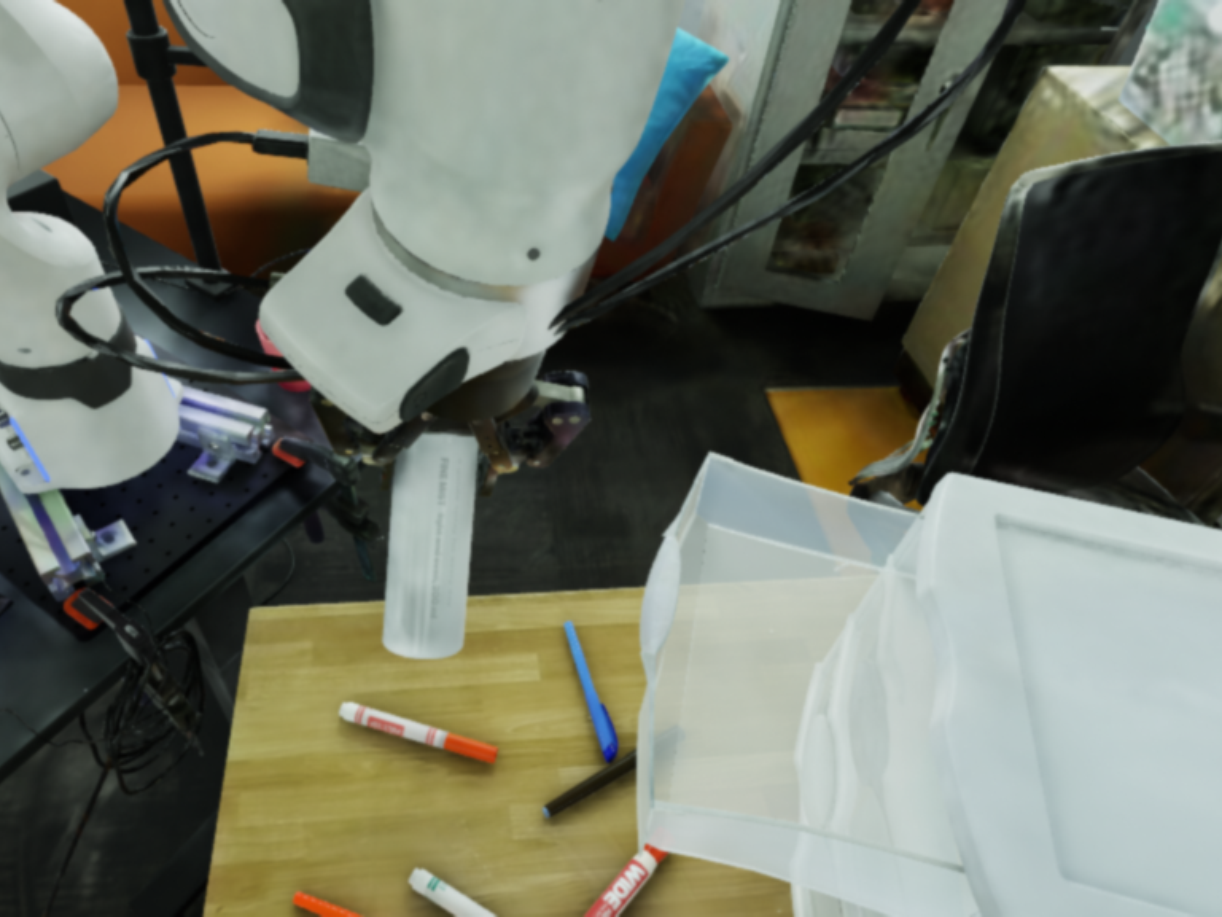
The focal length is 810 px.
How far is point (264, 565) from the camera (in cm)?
170.9
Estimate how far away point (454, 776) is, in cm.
67.5
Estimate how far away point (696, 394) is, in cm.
213.2
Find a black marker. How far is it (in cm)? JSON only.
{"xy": [605, 776], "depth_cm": 66.7}
